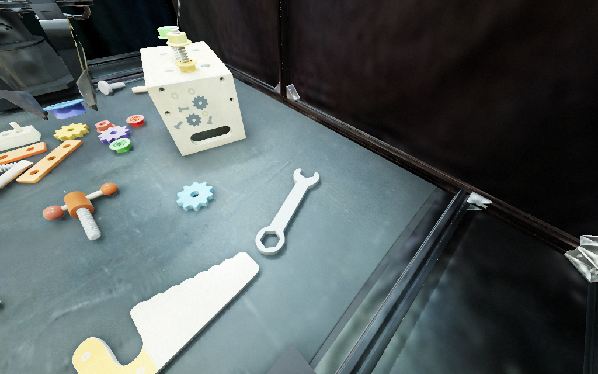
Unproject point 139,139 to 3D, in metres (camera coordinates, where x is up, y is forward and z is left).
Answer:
(0.097, 0.418, 0.329)

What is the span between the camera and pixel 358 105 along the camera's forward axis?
406 millimetres

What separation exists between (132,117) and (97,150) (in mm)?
102

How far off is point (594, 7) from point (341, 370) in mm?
398

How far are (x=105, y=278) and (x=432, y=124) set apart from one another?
50.1 centimetres

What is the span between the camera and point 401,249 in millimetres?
275

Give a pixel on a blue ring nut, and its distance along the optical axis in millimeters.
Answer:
(69, 112), 220 millimeters

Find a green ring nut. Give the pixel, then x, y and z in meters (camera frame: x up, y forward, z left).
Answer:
(124, 146), at (0.075, 0.383, 0.328)

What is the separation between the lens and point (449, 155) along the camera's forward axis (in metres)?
0.334

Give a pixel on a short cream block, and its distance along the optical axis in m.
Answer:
(30, 134), 0.394 m

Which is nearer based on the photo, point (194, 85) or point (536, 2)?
point (536, 2)

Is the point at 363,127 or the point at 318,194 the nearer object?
the point at 318,194

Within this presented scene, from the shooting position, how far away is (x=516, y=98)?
0.248 metres

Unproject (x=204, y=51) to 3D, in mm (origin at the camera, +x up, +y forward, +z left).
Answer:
(269, 405, 189)

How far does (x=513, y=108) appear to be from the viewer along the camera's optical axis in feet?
0.835

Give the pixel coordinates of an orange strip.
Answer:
[62, 151]

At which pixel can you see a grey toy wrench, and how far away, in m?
(294, 203), 0.308 m

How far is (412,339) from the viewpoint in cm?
21.0

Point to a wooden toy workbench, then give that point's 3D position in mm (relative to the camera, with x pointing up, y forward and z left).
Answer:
[179,96], at (142, 320, 188)

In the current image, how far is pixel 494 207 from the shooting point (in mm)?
305

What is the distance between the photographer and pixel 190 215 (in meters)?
0.301

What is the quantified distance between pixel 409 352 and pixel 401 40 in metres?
0.397

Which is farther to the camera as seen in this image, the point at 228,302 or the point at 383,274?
the point at 383,274
